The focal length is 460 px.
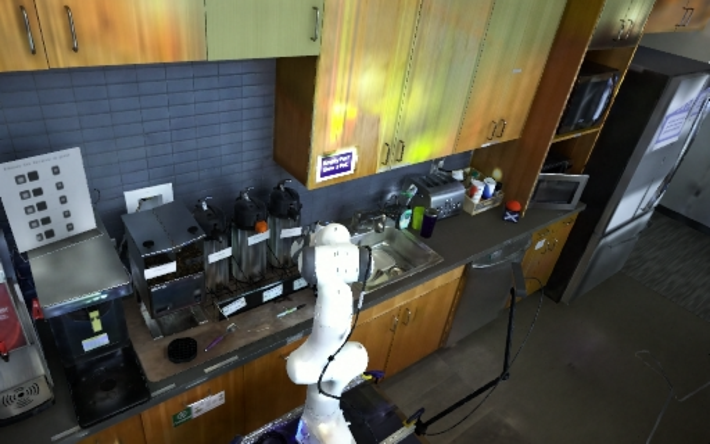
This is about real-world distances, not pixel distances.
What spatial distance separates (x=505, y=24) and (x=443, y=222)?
1.11 meters

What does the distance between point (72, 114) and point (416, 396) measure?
88.18 inches

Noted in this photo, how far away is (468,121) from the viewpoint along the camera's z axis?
2.38 metres

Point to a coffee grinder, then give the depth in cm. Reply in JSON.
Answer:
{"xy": [156, 304], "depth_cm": 166.0}

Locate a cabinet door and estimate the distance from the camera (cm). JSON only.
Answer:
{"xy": [494, 65], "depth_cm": 228.1}

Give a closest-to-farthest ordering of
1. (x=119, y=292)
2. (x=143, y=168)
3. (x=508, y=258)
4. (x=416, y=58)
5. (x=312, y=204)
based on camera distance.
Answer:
(x=119, y=292), (x=143, y=168), (x=416, y=58), (x=312, y=204), (x=508, y=258)

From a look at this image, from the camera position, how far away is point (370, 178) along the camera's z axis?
2615 mm

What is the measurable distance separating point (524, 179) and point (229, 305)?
1928 millimetres

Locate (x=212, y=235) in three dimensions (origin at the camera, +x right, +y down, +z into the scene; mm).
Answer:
(-554, 51, 1807)

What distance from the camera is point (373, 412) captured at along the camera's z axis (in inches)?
67.28

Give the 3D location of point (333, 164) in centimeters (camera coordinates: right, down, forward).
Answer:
(-9.0, -24.1, 194.3)

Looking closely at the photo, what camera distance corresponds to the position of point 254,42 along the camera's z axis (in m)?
1.47

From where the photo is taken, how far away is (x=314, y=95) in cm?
172.8

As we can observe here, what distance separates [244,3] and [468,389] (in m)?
2.42

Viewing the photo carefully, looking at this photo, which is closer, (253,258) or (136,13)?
(136,13)

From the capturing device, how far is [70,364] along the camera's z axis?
157.8 cm

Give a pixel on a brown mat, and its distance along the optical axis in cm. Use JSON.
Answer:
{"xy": [150, 357], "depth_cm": 169.2}

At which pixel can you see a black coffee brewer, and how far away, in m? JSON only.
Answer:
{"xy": [106, 389], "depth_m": 1.560}

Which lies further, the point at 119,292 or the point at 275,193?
the point at 275,193

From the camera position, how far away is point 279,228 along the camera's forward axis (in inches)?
80.74

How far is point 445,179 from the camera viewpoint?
2768 mm
